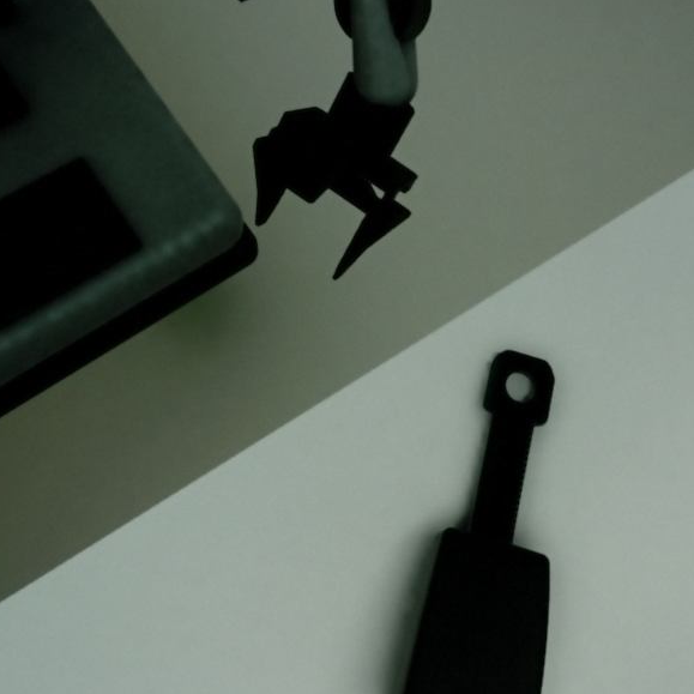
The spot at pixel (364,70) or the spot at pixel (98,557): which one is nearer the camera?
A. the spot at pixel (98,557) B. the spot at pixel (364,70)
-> A. the spot at pixel (98,557)
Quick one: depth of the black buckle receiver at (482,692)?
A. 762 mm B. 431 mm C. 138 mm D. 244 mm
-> D. 244 mm
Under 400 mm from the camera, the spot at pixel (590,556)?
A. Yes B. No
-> A. Yes
